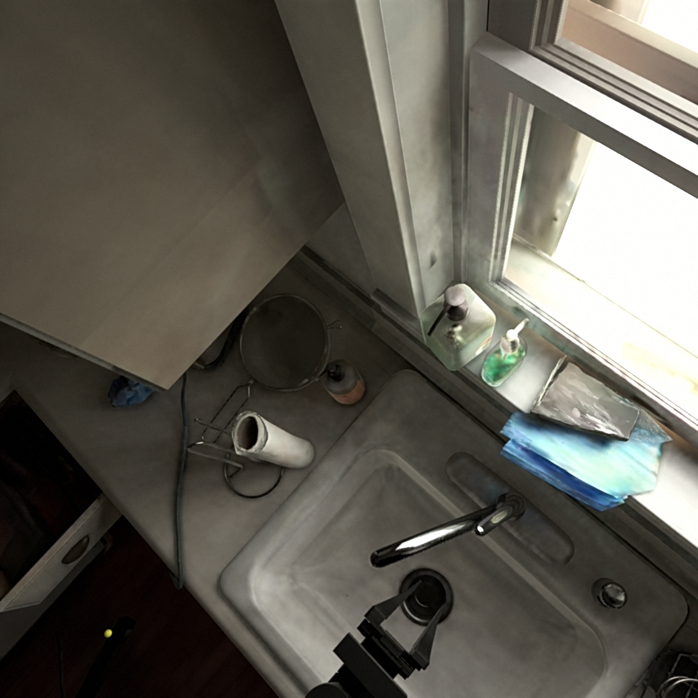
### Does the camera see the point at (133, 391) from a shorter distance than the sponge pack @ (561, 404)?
no

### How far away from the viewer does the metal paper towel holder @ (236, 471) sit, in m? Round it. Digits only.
1.12

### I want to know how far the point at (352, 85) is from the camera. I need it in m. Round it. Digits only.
0.42

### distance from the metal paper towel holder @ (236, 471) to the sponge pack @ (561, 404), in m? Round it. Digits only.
0.64

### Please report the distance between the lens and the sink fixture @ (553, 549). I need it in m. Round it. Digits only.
0.97

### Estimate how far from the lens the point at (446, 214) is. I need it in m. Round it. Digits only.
0.68

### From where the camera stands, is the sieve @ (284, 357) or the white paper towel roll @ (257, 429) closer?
white paper towel roll

